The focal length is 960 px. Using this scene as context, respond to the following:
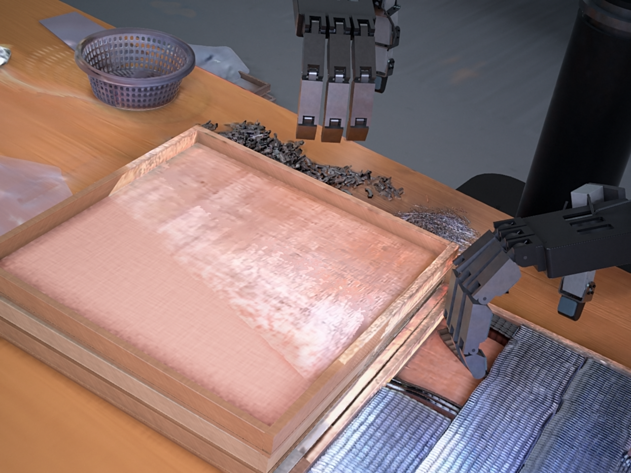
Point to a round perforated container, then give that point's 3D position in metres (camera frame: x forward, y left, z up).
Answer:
(127, 96), at (1.454, 0.284, 0.211)

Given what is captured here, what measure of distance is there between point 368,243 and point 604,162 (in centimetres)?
63.0

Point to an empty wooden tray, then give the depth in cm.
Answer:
[235, 288], 106.9 cm

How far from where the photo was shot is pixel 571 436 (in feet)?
3.297

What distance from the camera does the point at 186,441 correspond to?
94.8 centimetres

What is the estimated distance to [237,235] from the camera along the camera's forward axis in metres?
1.146

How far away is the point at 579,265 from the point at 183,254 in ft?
1.440

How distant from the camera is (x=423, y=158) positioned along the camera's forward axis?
2.961 meters

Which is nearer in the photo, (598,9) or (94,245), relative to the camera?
(94,245)

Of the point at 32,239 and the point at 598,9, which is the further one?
the point at 598,9

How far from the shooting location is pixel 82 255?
1081mm

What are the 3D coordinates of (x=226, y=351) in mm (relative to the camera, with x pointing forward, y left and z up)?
(987, 91, -117)

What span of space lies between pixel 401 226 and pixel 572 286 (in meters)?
0.214

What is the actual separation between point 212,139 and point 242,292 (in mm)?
298

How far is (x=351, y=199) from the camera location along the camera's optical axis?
47.27 inches

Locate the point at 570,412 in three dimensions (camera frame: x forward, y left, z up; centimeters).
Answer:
(103.2, -27.3, -18.8)

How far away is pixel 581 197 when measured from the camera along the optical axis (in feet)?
3.534

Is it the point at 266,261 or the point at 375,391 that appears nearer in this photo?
the point at 375,391

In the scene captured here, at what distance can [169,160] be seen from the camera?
1.258 metres
